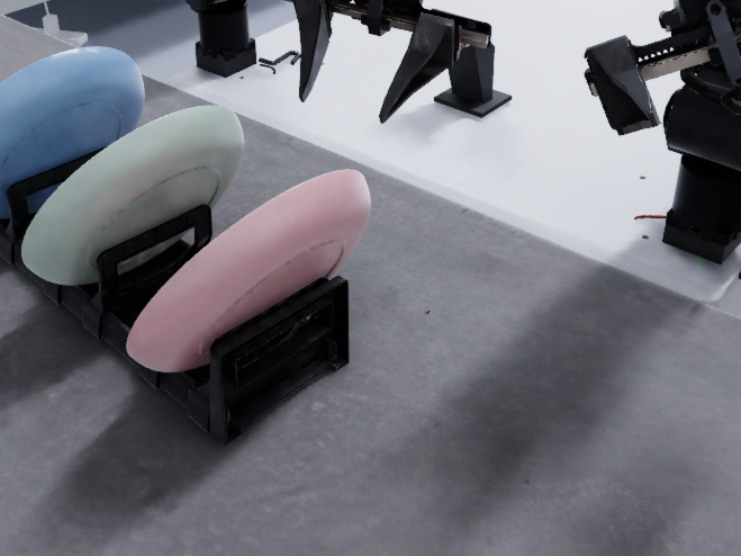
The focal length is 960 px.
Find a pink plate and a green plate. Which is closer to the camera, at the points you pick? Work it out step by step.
Pink plate: pixel (291, 251), depth ≈ 58.0 cm
Green plate: pixel (188, 163), depth ≈ 68.5 cm
Comparison: 58.0 < 68.5
Closer to the camera: pink plate
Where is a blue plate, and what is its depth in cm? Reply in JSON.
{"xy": [50, 102], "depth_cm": 75.4}
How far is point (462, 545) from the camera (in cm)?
56.8
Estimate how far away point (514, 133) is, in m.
1.013
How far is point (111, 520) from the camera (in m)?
0.590
